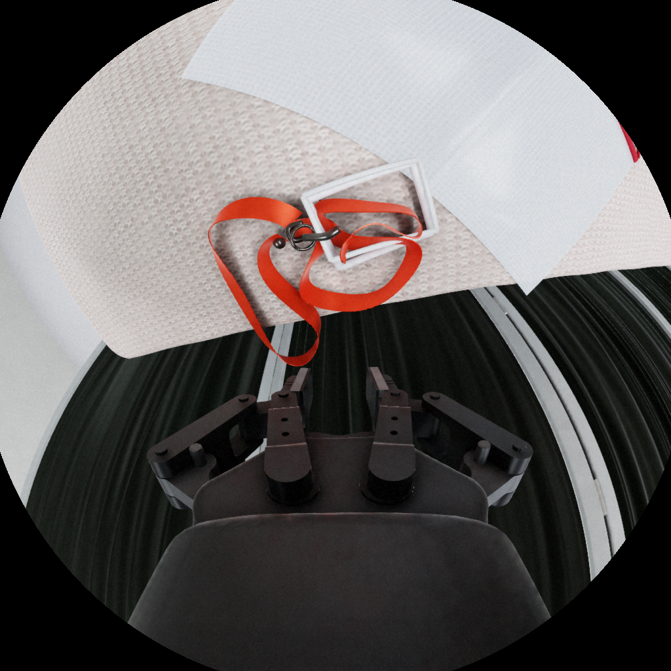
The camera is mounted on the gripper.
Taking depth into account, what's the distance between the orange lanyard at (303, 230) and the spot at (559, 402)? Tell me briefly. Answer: roughly 12.7 inches
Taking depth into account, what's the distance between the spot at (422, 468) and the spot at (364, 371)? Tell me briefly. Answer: roughly 13.8 inches
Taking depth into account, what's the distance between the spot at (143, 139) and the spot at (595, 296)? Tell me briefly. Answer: roughly 29.4 inches
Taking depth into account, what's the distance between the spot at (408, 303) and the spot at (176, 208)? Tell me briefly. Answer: roughly 16.7 inches
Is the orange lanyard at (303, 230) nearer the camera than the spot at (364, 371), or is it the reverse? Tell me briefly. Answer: The orange lanyard at (303, 230) is nearer.
